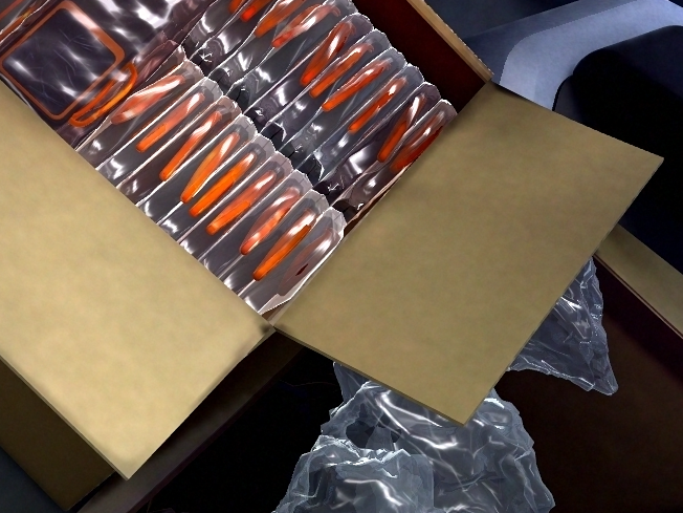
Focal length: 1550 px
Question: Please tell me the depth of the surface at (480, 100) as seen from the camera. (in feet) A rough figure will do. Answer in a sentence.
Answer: Looking through the camera, the surface at (480, 100) is about 4 ft away.

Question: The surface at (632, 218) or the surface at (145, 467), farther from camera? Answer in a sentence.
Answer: For the surface at (632, 218) versus the surface at (145, 467), the deeper object is the surface at (632, 218).

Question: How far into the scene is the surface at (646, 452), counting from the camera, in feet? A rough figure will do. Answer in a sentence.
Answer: In this image, the depth of the surface at (646, 452) is roughly 5 ft.

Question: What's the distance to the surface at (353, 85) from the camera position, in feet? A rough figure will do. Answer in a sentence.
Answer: Along the camera's viewing axis, the surface at (353, 85) is 4 ft out.

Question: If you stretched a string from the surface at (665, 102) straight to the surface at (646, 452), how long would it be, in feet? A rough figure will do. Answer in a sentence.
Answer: The segment joining the surface at (665, 102) and the surface at (646, 452) has a length of 1 ft.

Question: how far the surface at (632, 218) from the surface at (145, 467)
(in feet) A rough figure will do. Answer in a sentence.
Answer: The segment joining the surface at (632, 218) and the surface at (145, 467) has a length of 2 ft.

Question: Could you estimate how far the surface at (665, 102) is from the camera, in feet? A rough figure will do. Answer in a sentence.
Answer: The picture puts the surface at (665, 102) at a depth of 5 ft.

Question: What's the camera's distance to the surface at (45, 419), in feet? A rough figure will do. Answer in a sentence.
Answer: The z-distance from the camera to the surface at (45, 419) is 5 ft.

